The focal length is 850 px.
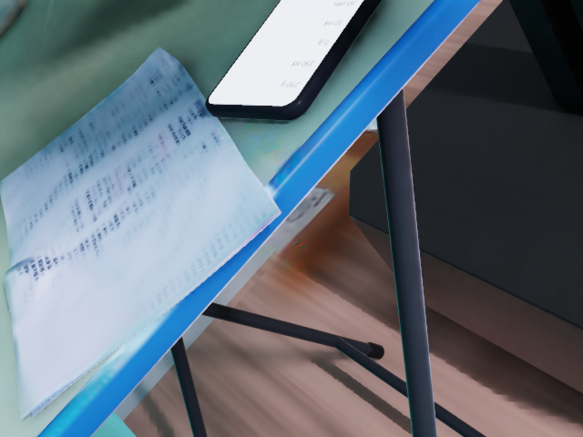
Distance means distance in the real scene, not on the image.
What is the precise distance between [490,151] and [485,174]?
40 mm

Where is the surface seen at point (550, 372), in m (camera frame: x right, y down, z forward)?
(0.332, 0.198, 1.086)

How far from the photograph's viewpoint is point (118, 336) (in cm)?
39.2

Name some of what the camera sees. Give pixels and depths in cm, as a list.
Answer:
- printed paper sheet [117, 177]: 48.8 cm
- smartphone [308, 55]: 44.8 cm

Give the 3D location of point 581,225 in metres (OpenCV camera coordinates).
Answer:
(0.327, 0.008, 0.954)

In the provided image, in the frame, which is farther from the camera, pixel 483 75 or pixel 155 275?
pixel 483 75

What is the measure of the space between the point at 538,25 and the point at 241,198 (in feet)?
2.277

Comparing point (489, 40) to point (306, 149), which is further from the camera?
point (489, 40)

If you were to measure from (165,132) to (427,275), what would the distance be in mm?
704

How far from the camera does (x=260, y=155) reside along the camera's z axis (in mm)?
430

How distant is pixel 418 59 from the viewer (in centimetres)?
42.9

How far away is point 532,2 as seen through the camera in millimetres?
963

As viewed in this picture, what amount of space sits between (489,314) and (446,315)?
0.549ft

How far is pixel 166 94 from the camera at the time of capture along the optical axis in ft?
1.714

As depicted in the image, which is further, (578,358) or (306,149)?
(578,358)

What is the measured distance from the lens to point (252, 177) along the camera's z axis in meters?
0.417

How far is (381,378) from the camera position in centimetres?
115.3

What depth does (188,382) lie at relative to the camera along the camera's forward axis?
3.719 feet
